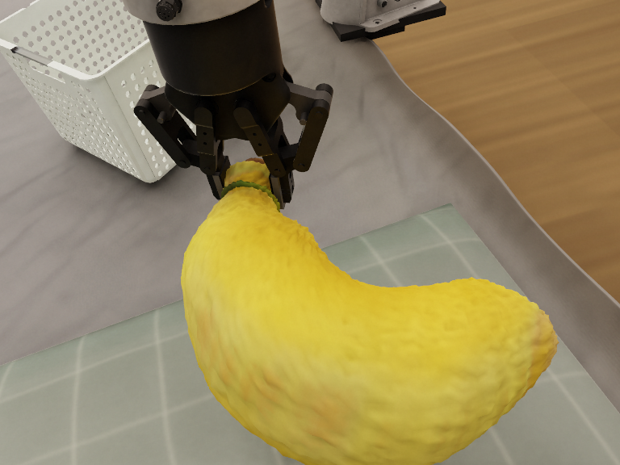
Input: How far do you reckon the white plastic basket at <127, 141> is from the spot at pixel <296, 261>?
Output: Approximately 18.2 in
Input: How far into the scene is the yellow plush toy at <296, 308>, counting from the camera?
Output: Approximately 11.1 in
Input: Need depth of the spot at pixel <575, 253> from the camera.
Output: Approximately 50.3 in
